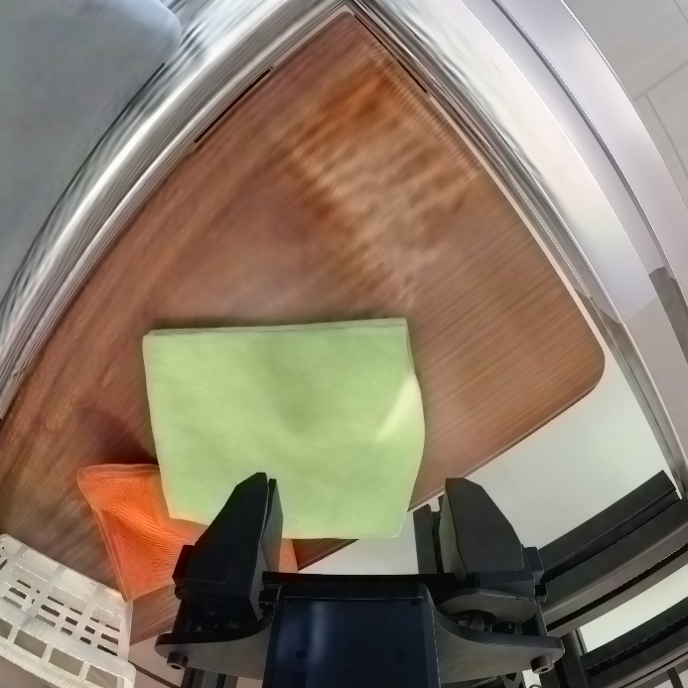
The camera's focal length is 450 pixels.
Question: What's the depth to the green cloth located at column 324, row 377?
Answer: 166 mm

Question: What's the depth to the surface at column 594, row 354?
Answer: 161 mm

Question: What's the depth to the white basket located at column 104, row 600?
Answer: 254 mm

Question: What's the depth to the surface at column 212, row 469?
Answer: 179 mm

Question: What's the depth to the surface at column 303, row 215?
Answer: 146 mm

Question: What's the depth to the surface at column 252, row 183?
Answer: 142 mm

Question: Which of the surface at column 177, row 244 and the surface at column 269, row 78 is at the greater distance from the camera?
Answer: the surface at column 177, row 244

